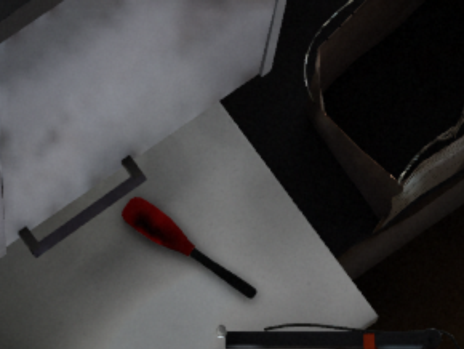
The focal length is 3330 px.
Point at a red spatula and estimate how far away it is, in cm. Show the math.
Position in the image: (159, 231)
Edge pixels: (126, 203), (252, 298)
Apparent span = sqrt((252 - 126)**2 + (298 - 203)**2) = 158 px
True span ~ 22.3 cm
Depth = focal length * true span / apparent span = 3330 * 22.3 / 158 = 470.0 cm
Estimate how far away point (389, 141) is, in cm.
519.5
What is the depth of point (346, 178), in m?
5.19
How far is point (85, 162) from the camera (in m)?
4.04
